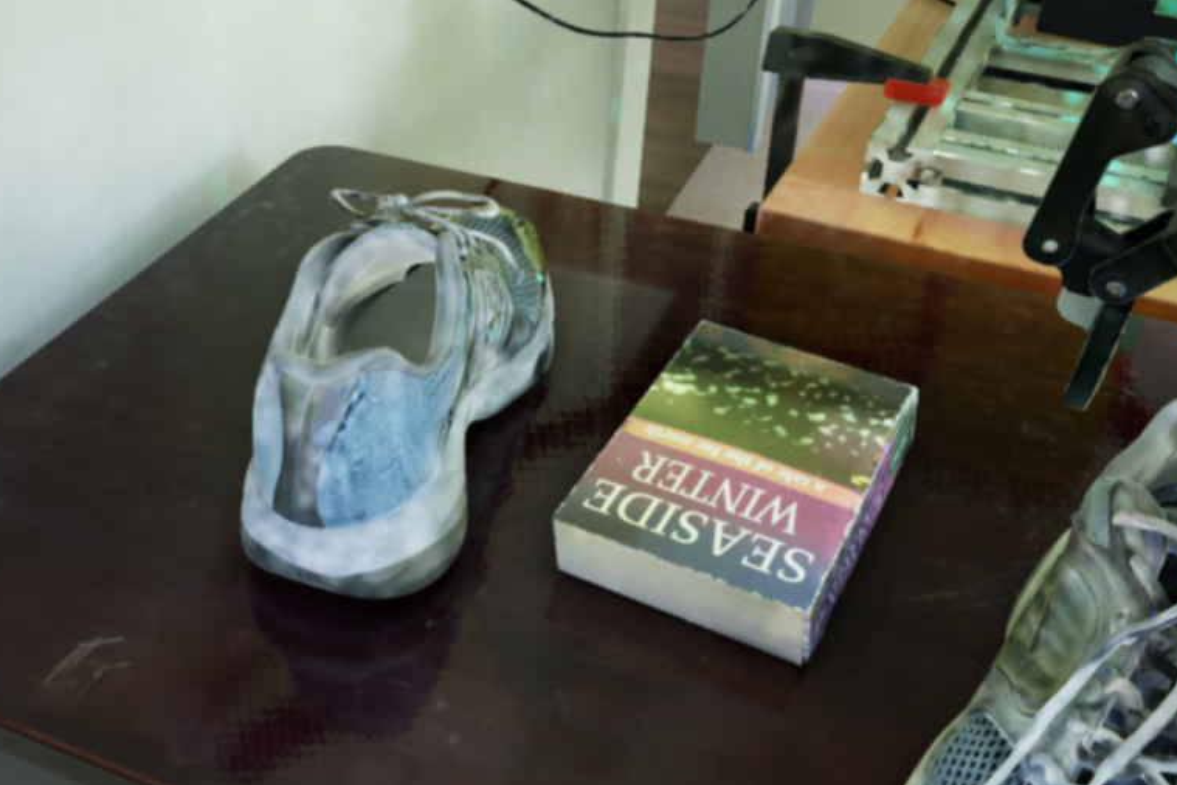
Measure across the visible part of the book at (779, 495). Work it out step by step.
True size ≈ 11.4 cm
Endpoints: (617, 430), (869, 532)
Apparent size = sqrt((869 - 617)^2 + (532 - 430)^2) = 272 px
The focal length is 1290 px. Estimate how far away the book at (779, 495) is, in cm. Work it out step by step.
Depth = focal length * true size / apparent size = 1290 * 11.4 / 272 = 54.1 cm
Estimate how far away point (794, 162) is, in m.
0.87
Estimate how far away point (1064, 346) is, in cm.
67.5
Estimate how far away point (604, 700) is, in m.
0.48
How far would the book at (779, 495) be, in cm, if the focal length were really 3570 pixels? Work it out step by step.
Depth = focal length * true size / apparent size = 3570 * 11.4 / 272 = 149.6 cm
